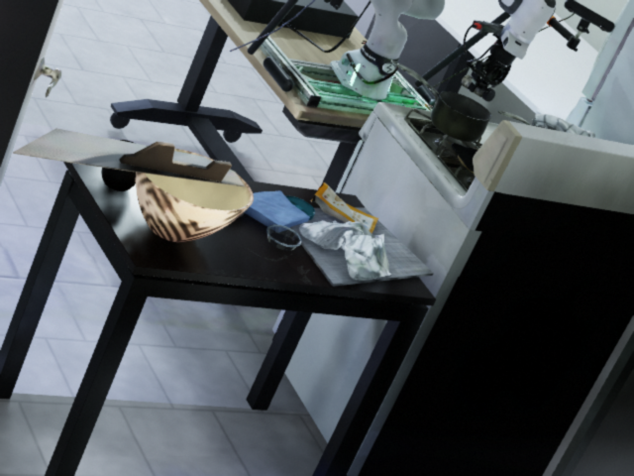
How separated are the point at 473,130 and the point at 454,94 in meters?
0.16

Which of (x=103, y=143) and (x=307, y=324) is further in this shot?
(x=307, y=324)

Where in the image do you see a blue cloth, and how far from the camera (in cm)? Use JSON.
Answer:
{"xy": [264, 202], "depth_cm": 439.1}

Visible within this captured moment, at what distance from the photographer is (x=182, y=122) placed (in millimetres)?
6253

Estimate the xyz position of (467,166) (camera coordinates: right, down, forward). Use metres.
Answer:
(0.417, -0.200, 4.630)

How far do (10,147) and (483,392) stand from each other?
155.6 cm

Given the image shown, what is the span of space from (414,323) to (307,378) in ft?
2.49

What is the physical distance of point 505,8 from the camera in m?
4.70

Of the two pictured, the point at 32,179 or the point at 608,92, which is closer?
the point at 608,92

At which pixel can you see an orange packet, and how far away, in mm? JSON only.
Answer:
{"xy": [332, 208], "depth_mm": 4502}

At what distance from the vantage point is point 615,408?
202.12 inches

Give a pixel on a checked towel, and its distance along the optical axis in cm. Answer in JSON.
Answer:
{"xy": [359, 256], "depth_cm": 427.3}

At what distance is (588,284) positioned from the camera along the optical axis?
4781 mm

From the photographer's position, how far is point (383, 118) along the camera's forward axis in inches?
191.94

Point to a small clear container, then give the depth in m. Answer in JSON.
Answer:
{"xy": [278, 240], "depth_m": 4.293}

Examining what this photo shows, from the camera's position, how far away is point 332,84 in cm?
531.3

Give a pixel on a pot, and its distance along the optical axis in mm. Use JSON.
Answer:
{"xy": [459, 111], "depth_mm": 4937}

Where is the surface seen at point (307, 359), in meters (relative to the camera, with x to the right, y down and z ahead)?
(-0.029, 0.370, 5.081)

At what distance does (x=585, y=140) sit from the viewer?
451.3 centimetres

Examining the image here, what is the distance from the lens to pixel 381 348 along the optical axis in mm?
4425

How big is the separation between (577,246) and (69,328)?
1515 mm

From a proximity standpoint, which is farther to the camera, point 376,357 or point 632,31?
point 632,31
